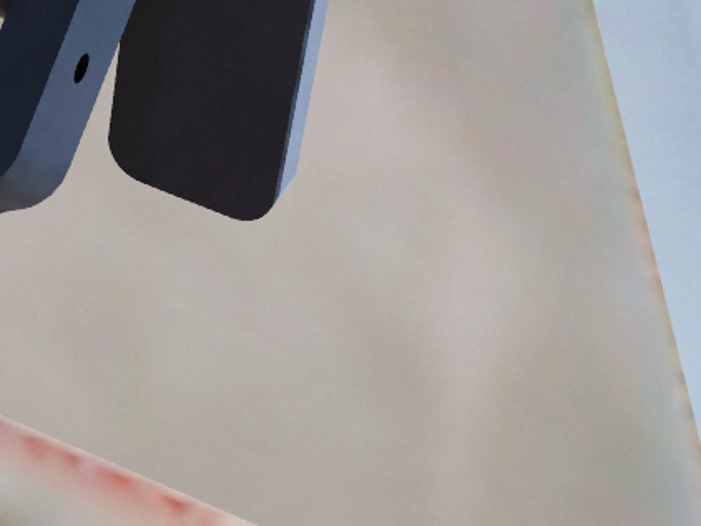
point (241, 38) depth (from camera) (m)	0.266
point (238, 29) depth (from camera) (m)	0.265
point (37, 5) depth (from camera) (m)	0.176
